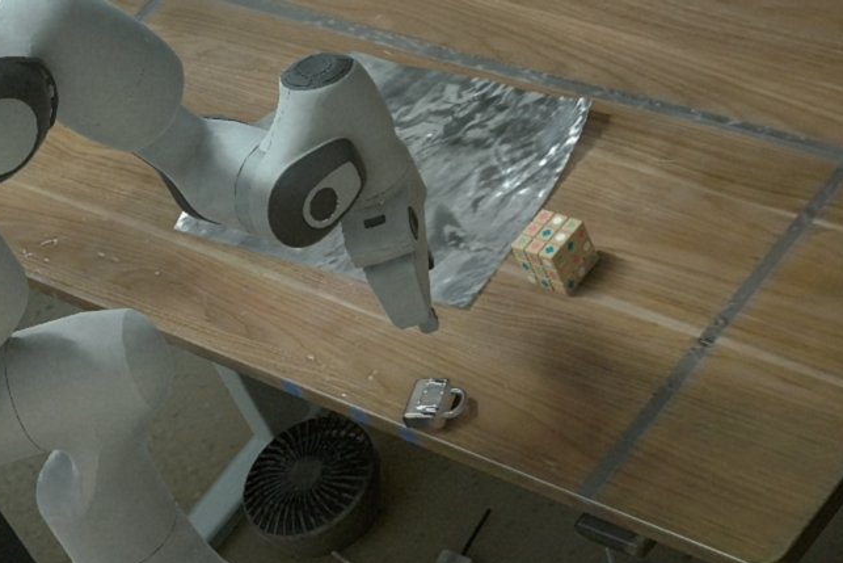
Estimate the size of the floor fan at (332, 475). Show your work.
Actual size ~ 20.6 cm
Endpoints: (259, 534), (374, 442)
Apparent size = sqrt((374 - 259)**2 + (534 - 442)**2) = 147 px
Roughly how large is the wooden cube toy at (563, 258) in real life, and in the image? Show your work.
Actual size ~ 7.8 cm
Endpoints: (526, 227), (584, 276)
Apparent size = sqrt((584 - 526)**2 + (276 - 227)**2) = 76 px
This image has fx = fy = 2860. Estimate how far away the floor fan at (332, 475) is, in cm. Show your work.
Distance = focal length * actual size / apparent size = 2860 * 20.6 / 147 = 400.8 cm
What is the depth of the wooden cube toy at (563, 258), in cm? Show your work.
Distance = focal length * actual size / apparent size = 2860 * 7.8 / 76 = 293.5 cm
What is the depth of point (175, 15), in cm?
350.9
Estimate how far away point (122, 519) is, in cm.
258.6
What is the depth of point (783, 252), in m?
2.852
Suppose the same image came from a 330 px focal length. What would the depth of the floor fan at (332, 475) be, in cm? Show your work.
Distance = focal length * actual size / apparent size = 330 * 20.6 / 147 = 46.2 cm
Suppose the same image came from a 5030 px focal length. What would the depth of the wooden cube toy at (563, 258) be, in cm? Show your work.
Distance = focal length * actual size / apparent size = 5030 * 7.8 / 76 = 516.2 cm
